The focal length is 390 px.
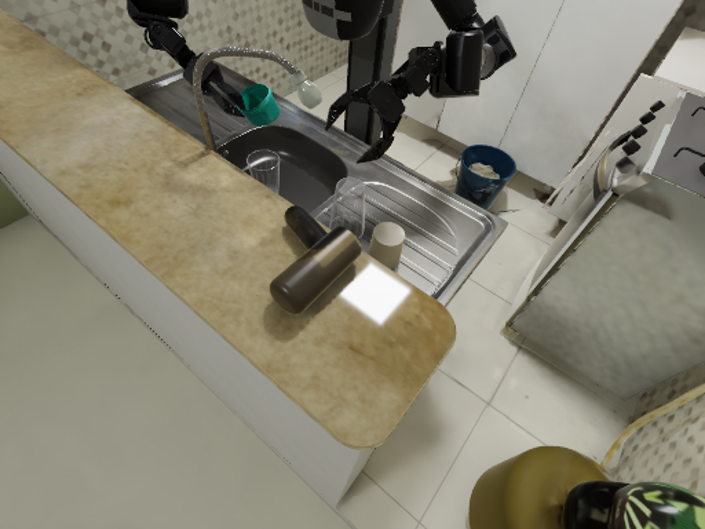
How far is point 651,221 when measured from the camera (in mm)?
1083

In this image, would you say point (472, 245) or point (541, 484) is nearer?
point (472, 245)

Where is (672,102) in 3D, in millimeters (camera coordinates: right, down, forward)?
(1043, -527, 1258)

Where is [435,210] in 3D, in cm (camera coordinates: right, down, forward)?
(22.4, -14.6, 103.9)

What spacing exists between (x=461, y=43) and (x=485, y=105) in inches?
59.68

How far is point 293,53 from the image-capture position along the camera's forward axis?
266.7cm

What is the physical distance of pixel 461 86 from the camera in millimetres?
807

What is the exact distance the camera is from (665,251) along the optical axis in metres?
1.109

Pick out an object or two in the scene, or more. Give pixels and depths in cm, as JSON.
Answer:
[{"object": "hair dryer", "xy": [329, 248], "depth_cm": 57.8}, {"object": "teal plastic tub", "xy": [255, 110], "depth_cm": 99.8}, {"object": "tap", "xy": [313, 98], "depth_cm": 67.6}, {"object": "blue bucket", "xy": [492, 188], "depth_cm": 206.6}]

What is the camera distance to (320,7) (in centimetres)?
114.2

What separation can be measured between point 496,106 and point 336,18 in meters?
1.279

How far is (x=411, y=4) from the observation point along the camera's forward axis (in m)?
2.061

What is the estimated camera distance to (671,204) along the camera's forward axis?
3.376 feet

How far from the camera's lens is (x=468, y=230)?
3.289 feet

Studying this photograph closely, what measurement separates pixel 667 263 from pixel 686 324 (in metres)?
0.234

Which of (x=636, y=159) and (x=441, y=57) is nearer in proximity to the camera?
(x=441, y=57)

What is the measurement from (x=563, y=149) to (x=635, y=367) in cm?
114.7

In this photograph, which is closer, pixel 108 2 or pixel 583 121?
pixel 108 2
